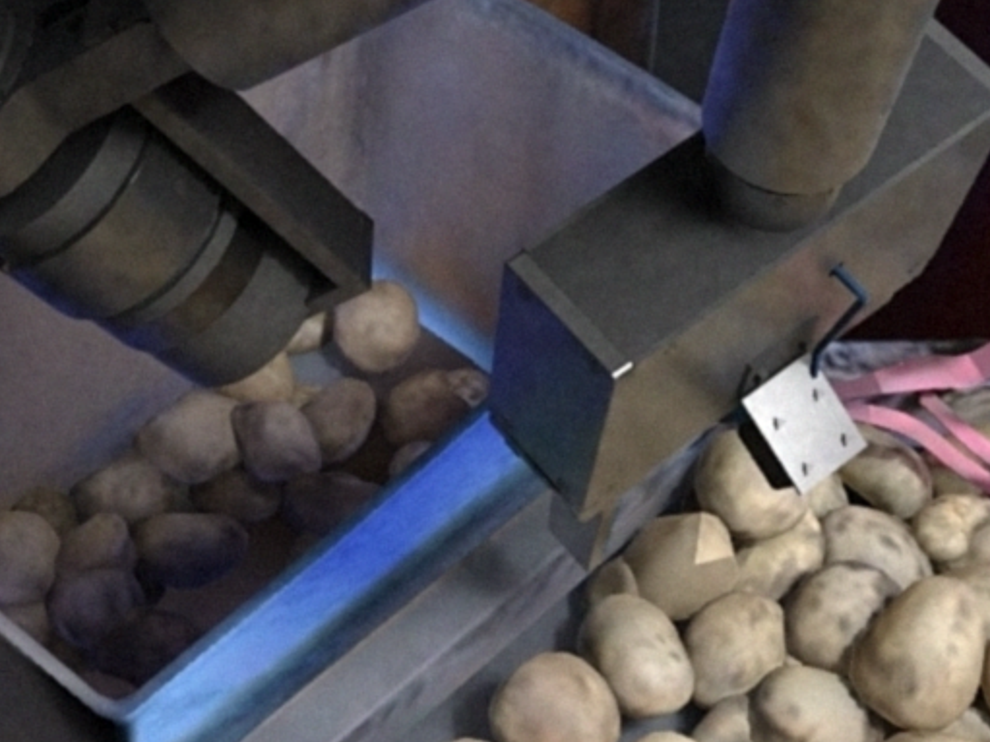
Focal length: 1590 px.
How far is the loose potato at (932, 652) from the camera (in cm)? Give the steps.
Actual size: about 5.5 cm
Edges: (878, 712), (978, 602)
Size in the image = sqrt((978 - 878)^2 + (712 - 602)^2) = 149 px
Depth = focal length * actual size / size in the image = 1590 * 5.5 / 149 = 58.7 cm
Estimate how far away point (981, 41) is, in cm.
79.9
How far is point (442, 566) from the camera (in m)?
0.73
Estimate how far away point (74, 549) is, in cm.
83.0
